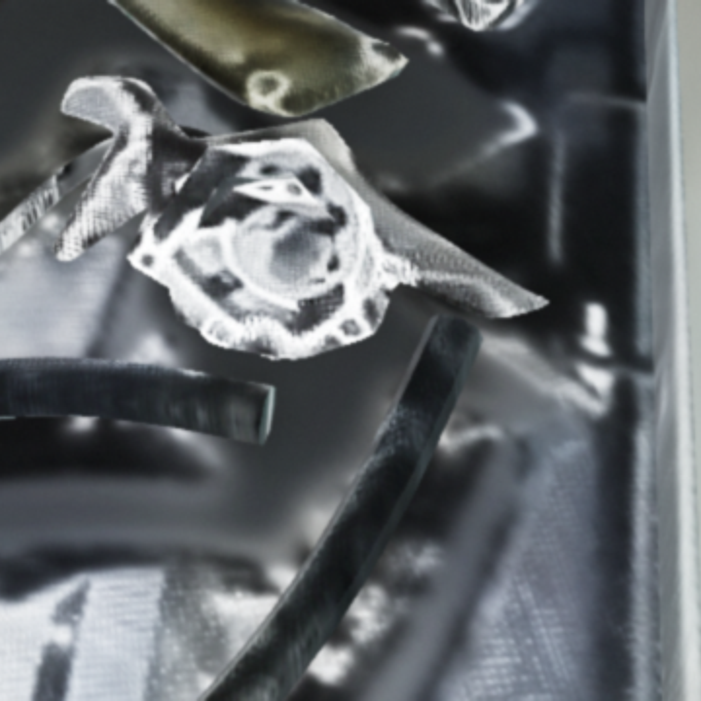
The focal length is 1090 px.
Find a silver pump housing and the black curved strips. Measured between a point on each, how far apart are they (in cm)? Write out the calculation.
Silver pump housing: at (277, 226), depth ~ 43.3 cm
Black curved strips: at (178, 392), depth ~ 40.1 cm
Gap across the image ~ 7.4 cm
Depth gap = 43.3 - 40.1 = 3.2 cm
Straight-line distance = sqrt(gap across the image**2 + depth gap**2) = sqrt(7.4**2 + 3.2**2) = 8.1 cm
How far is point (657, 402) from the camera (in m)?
0.420
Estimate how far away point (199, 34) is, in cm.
46.2
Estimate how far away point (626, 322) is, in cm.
43.9
